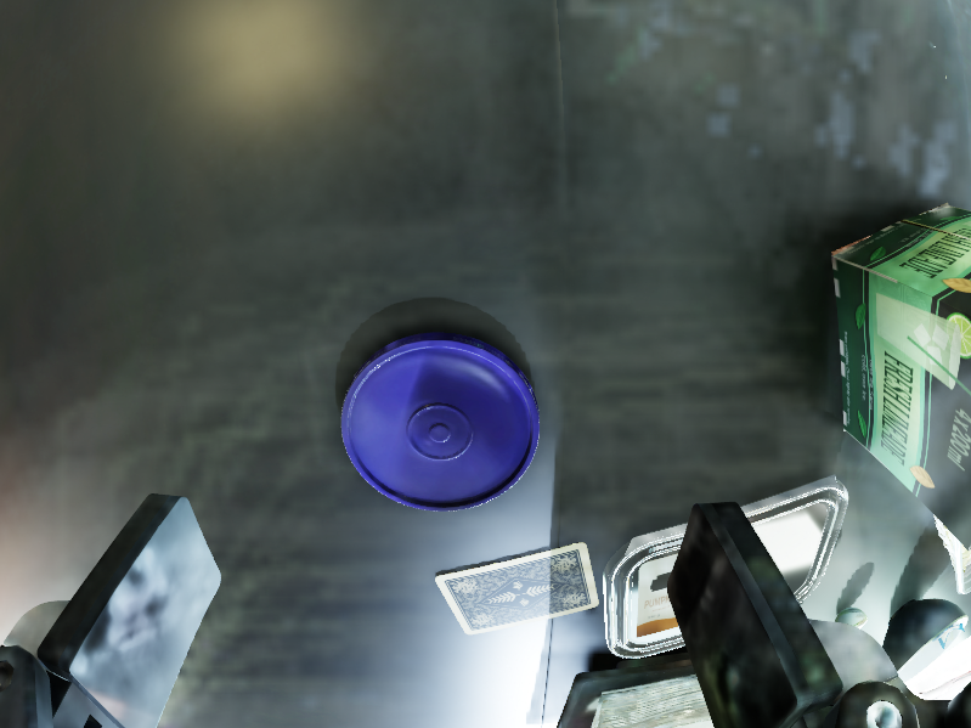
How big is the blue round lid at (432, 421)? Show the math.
Physical size: about 8.7 cm
Edges: (341, 421), (539, 421)
Apparent size = 539 - 341 = 198 px
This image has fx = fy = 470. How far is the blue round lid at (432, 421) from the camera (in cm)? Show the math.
Depth = focal length * physical size / apparent size = 470 * 8.7 / 198 = 20.7 cm
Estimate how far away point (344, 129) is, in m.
0.155
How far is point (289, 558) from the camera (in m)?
0.252
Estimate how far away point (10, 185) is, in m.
0.143
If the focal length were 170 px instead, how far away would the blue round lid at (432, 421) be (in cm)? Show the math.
Depth = focal length * physical size / apparent size = 170 * 8.7 / 198 = 7.5 cm
